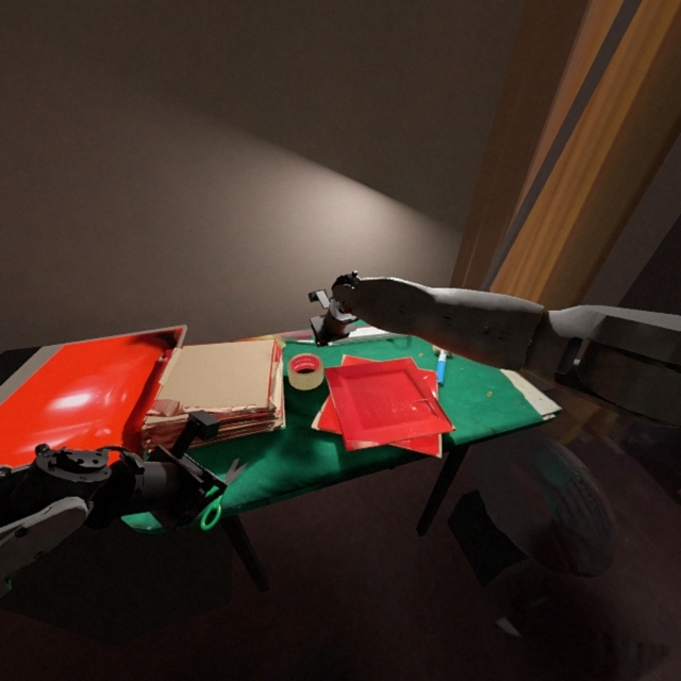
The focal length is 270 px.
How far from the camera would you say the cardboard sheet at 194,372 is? 612 mm.
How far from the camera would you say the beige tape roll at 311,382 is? 673 mm.
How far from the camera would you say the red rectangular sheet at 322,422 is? 577 mm.
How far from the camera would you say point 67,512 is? 228 mm.
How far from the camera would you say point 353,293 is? 489 mm.
